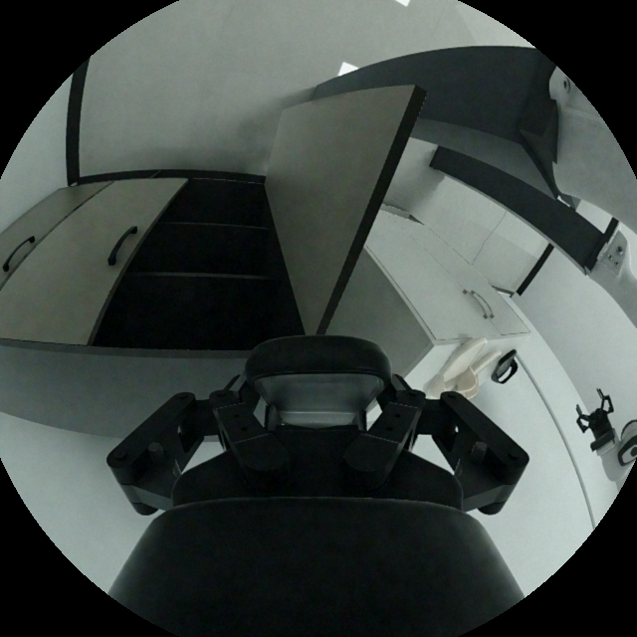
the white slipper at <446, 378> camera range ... 476mm
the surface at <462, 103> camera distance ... 160mm
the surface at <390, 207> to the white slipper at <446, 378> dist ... 936mm
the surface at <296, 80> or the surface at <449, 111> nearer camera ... The surface at <449, 111>
